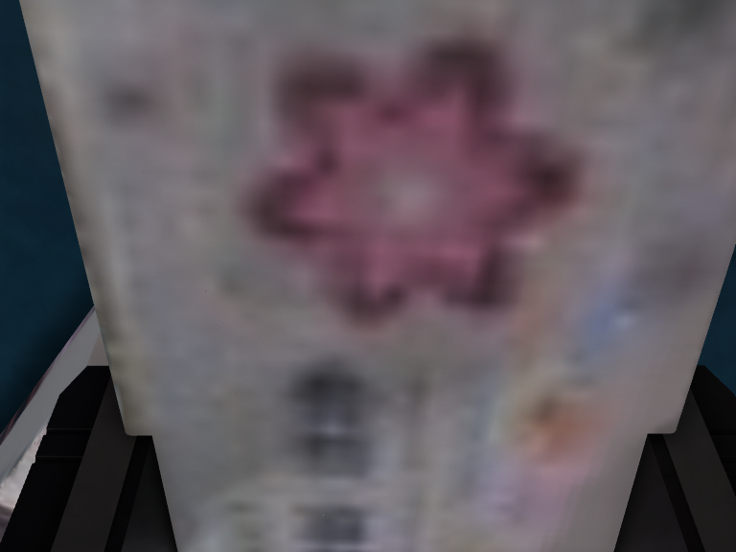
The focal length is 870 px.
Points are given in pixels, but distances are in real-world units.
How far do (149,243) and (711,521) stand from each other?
59 millimetres

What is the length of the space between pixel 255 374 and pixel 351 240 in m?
0.019

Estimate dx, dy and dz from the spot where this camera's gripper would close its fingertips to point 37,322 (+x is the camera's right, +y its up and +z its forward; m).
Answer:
(-0.097, 0.002, 0.131)

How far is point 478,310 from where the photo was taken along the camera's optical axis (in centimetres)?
8.2

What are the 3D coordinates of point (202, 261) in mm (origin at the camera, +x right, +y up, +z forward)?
(-15, 1, 78)

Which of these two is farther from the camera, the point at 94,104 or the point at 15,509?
the point at 15,509

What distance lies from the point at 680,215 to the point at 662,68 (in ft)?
0.047

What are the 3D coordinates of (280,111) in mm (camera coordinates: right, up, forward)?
(-7, 13, 69)

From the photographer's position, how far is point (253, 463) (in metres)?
0.095

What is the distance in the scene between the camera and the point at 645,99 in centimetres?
6.9

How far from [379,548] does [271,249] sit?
0.046 metres

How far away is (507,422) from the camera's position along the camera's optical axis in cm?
9.1

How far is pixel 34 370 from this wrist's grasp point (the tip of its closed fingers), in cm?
17.6

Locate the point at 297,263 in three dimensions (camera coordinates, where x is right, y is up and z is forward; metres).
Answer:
(-0.006, 0.001, 0.079)

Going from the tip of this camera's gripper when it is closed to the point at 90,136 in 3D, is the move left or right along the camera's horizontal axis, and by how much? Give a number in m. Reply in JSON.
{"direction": "left", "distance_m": 0.026}

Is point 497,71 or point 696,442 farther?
point 696,442

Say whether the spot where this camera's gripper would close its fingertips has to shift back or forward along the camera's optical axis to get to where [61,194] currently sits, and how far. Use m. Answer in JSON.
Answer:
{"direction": "forward", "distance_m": 0.106}

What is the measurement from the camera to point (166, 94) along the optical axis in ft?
0.224

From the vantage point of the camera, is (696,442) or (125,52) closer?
(125,52)

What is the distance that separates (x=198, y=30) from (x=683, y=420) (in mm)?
65

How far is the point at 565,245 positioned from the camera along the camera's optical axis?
7.7cm

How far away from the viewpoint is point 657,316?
0.083 metres

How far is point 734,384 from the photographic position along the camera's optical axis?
260 millimetres

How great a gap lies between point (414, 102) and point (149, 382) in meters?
0.040

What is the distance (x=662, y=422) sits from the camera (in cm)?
9.1
